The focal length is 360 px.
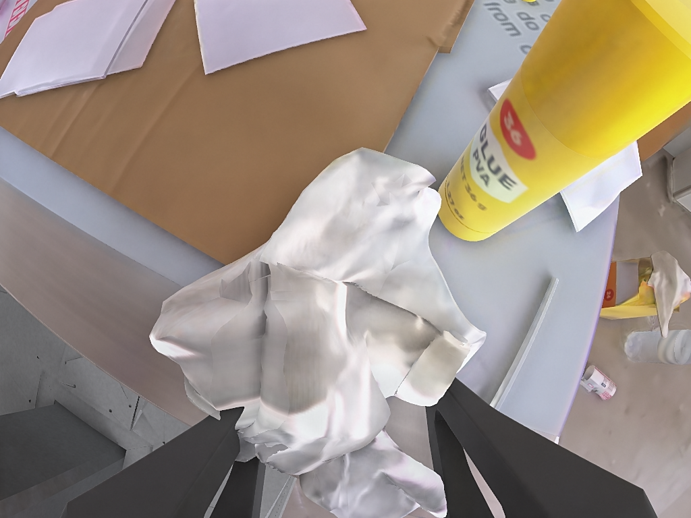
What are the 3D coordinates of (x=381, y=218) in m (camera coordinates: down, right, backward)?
(-0.011, 0.010, -0.099)

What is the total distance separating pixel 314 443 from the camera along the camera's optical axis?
0.245 ft

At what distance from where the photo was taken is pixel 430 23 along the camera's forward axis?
0.495 feet

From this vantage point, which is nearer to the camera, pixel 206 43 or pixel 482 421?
pixel 482 421

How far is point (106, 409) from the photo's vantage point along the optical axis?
31.8cm

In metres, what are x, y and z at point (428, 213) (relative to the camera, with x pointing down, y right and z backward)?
(-0.013, 0.024, -0.099)

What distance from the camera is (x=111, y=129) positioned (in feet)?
0.454

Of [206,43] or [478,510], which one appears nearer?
[478,510]

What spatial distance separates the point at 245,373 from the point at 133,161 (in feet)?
0.373

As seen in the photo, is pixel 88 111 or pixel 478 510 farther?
pixel 88 111

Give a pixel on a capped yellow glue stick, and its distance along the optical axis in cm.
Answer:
(516,146), 7.2 cm

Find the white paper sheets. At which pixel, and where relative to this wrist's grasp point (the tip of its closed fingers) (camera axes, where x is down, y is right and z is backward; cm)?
(77,27), offset (-18.9, -17.3, -4.1)

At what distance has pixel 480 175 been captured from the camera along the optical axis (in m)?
0.093

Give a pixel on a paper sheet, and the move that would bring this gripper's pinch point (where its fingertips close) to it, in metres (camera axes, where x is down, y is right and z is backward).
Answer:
[135,48], offset (-0.153, -0.113, -0.037)

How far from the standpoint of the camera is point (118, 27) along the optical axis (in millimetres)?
148

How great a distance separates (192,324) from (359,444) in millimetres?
49

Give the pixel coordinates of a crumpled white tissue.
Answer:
(260, 347)

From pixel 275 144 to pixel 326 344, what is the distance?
90mm

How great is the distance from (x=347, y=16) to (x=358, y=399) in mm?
167

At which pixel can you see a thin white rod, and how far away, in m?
(524, 348), 0.124 m

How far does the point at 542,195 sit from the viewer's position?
83 mm

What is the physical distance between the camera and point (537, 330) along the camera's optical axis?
0.125 meters
